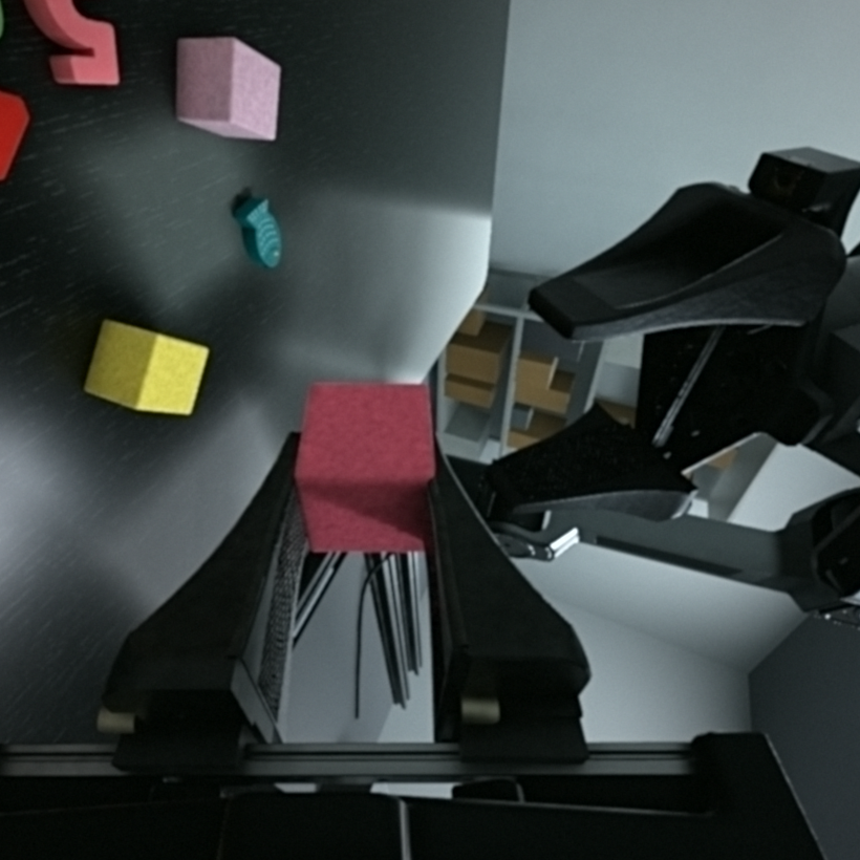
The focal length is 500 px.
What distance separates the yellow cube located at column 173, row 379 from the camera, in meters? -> about 0.232 meters
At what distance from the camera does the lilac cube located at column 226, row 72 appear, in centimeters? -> about 22.1 centimeters
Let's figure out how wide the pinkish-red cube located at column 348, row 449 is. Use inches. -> about 1.3 inches
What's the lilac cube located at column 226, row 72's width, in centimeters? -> about 4.6 centimeters
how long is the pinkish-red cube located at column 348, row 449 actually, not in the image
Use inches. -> about 1.9 inches
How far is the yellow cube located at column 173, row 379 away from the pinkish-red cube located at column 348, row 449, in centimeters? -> about 14.0 centimeters
